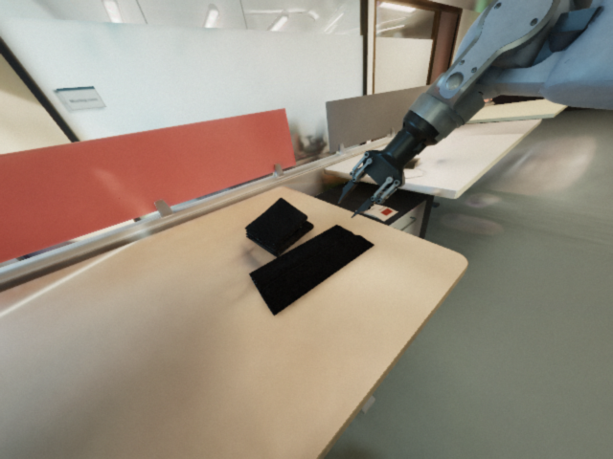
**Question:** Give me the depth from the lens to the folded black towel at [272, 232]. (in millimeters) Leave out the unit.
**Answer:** 548

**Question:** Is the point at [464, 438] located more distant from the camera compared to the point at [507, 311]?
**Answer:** no

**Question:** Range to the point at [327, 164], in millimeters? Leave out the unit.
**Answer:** 1236

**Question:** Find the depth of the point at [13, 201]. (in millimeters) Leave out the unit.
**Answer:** 583

